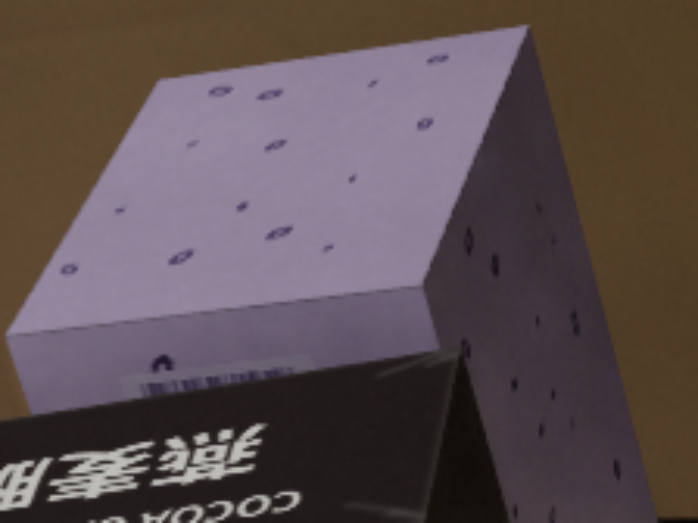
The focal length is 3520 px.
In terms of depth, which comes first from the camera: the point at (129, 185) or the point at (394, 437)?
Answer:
point at (394, 437)
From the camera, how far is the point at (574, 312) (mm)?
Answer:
739
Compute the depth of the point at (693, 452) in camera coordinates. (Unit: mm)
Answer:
811
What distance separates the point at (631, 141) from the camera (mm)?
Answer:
775
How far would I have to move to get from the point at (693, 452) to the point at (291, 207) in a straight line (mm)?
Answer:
166
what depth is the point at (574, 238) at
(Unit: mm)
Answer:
746
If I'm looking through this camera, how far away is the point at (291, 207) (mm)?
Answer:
683
